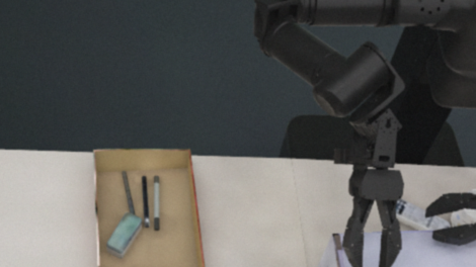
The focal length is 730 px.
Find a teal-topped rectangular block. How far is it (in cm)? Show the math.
Location: (121, 240)
Edges: (112, 254), (136, 215)
Span in pixels = sqrt((136 - 112)**2 + (254 - 215)**2) = 46 px
True span ~ 10.3 cm
Depth = focal length * true span / span in pixels = 730 * 10.3 / 46 = 163.5 cm
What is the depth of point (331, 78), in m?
1.249
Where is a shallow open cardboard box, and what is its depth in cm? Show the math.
Location: (147, 260)
Edges: (96, 219), (198, 215)
Span in pixels = sqrt((198 - 96)**2 + (219 - 215)**2) = 102 px
True span ~ 23.2 cm
Depth = focal length * true span / span in pixels = 730 * 23.2 / 102 = 166.0 cm
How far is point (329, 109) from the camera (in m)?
1.276
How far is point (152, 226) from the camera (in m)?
1.663
